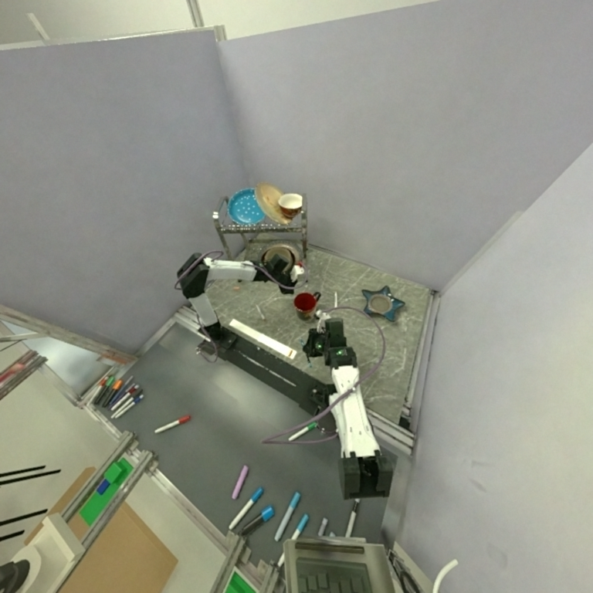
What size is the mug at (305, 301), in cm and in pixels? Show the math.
Real size ≈ 13.7 cm
Edges: (300, 319), (309, 292)
Size in the image = √((309 − 300)² + (319 − 292)²) = 28 px
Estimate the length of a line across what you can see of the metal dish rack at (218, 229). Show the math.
Real size ≈ 39.3 cm
Edges: (217, 232), (307, 230)
Size in the image = √((307 − 217)² + (232 − 230)²) = 90 px
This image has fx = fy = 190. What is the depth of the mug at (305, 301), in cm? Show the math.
Distance from the camera = focal length × real size ÷ size in the image = 190 × 13.7 ÷ 28 = 93.0 cm
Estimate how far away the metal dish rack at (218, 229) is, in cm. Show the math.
Distance from the camera = focal length × real size ÷ size in the image = 190 × 39.3 ÷ 90 = 83.0 cm
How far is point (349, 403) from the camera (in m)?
0.438
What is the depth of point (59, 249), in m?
0.584
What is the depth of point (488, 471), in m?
0.414
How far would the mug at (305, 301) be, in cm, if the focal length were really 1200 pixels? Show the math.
Distance from the camera = focal length × real size ÷ size in the image = 1200 × 13.7 ÷ 28 = 587.1 cm
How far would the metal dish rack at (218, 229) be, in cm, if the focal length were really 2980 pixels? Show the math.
Distance from the camera = focal length × real size ÷ size in the image = 2980 × 39.3 ÷ 90 = 1301.3 cm
